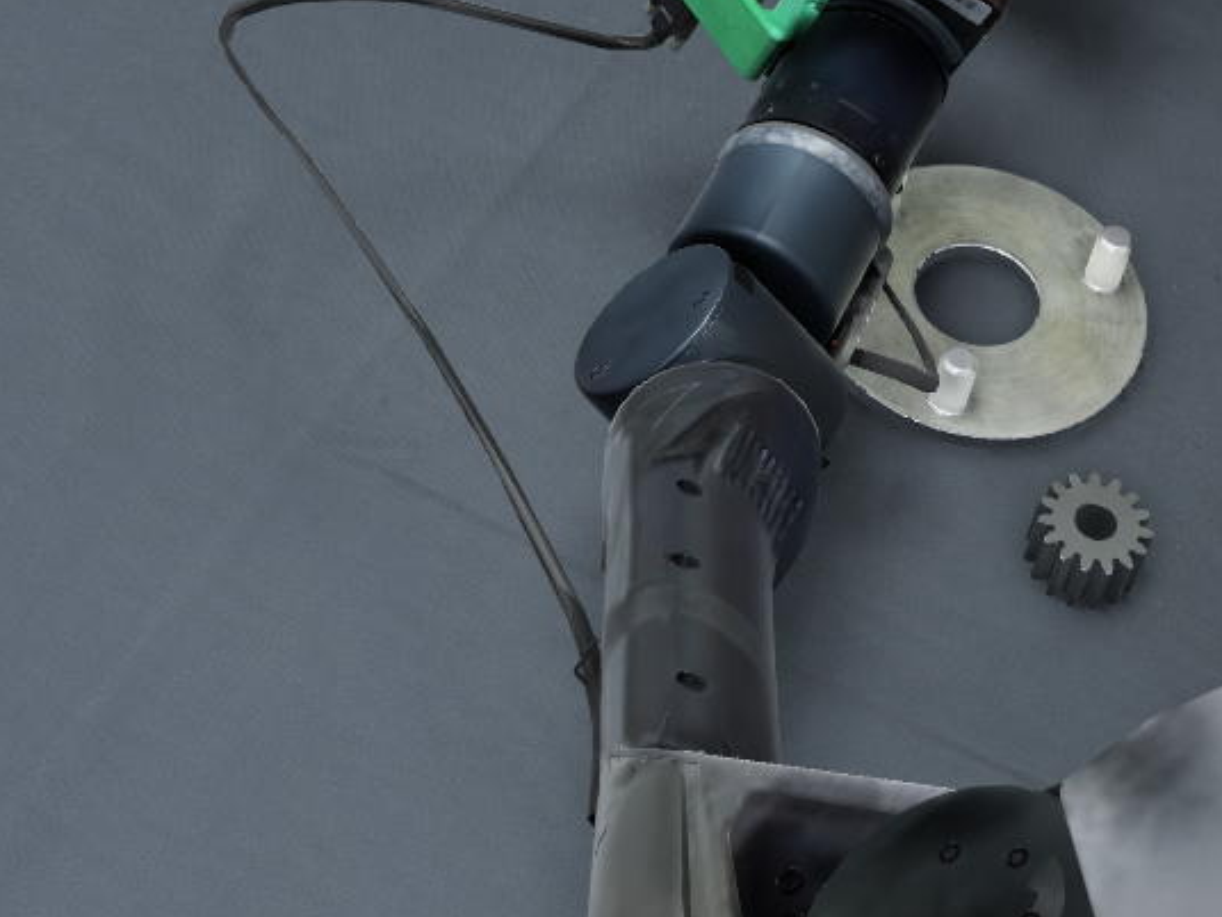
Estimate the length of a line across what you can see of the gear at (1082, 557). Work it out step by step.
Physical size: about 4.6 cm
Opposite edges: (1065, 604), (1109, 484)
Size in pixels = sqrt((1109 - 1065)^2 + (604 - 484)^2) = 128 px
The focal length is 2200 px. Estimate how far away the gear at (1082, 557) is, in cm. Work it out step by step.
Depth = focal length * physical size / size in pixels = 2200 * 4.6 / 128 = 79.1 cm
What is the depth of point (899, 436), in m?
0.831
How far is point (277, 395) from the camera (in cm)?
80.9
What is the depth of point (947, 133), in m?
0.940
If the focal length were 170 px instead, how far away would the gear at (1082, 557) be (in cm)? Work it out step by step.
Depth = focal length * physical size / size in pixels = 170 * 4.6 / 128 = 6.1 cm
